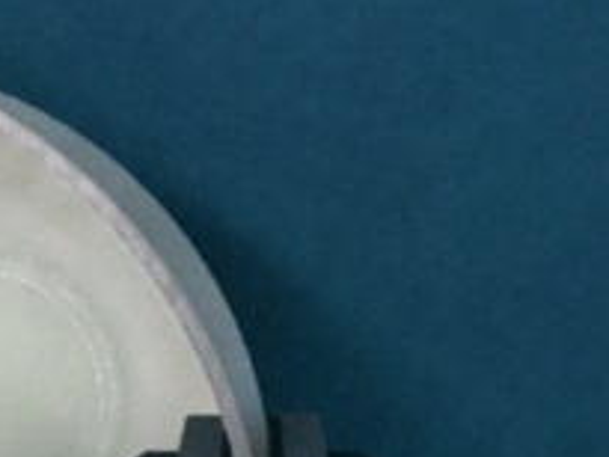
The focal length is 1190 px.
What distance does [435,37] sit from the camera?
0.631 feet

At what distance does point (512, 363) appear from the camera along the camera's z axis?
0.200m

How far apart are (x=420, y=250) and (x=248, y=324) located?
0.107 ft

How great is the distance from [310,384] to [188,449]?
0.066 meters

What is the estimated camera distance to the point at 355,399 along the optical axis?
0.675ft

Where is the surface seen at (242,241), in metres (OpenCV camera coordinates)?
(-0.011, 0.002, 0.204)

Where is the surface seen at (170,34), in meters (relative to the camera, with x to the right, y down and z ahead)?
(-0.022, -0.033, 0.199)

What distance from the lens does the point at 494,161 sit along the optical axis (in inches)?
7.66

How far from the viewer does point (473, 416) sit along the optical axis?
0.667 ft

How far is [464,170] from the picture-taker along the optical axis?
0.642 feet

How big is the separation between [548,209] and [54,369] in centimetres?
8.5

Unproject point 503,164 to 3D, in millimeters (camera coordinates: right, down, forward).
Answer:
(32, -10, 194)

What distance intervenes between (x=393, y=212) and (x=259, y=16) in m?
0.039

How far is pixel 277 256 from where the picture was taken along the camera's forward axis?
203 mm

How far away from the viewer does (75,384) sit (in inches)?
7.77

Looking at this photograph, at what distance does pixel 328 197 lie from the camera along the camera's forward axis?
0.656 feet

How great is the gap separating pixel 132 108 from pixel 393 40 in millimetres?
46

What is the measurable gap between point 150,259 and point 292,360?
79 mm
